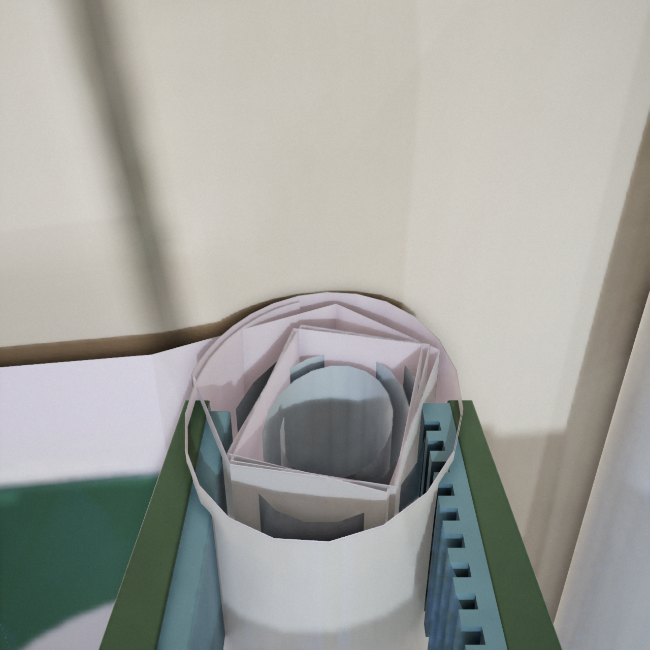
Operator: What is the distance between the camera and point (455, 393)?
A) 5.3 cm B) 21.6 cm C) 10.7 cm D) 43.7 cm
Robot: C
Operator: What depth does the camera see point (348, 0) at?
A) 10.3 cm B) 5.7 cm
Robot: A
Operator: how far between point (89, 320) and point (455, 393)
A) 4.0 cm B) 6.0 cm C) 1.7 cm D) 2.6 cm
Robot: B
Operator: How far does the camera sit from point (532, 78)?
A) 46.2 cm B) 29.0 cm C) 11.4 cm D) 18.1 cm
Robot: C
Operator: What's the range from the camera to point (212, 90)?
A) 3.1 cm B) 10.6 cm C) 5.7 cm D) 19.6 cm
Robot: B
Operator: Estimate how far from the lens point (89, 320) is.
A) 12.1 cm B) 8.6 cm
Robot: A
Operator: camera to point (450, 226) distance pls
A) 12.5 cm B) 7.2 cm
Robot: A
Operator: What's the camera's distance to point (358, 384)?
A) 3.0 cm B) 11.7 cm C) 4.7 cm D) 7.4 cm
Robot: B
